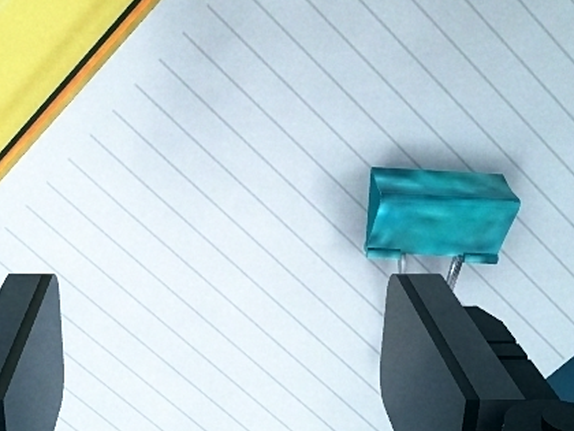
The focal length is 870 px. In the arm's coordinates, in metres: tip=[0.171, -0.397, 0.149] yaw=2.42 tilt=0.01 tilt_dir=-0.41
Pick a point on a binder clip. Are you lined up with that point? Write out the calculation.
Binder clip: at (427, 227)
Going straight down, the gripper lands at: (214, 171)
Error right in the image ≈ 0.050 m
Error up in the image ≈ -0.011 m
Image right, in the arm's axes = (cos(yaw), sin(yaw)) = (cos(2.42), sin(2.42)) = (-0.751, 0.661)
Image up, in the arm's axes = (-sin(yaw), cos(yaw)) = (-0.661, -0.751)
Move = error right * image right + error up * image up = 0.050 * (-0.751, 0.661) + (-0.011) * (-0.661, -0.751) = (-0.030, 0.041) m
New position = tip + move = (0.171, -0.397) + (-0.030, 0.041) = (0.141, -0.356) m
Distance to move = sqrt((-0.030)^2 + 0.041^2) = 0.051 m
Lined up (within 0.02 m)? 0.051 >= 0.02, so no
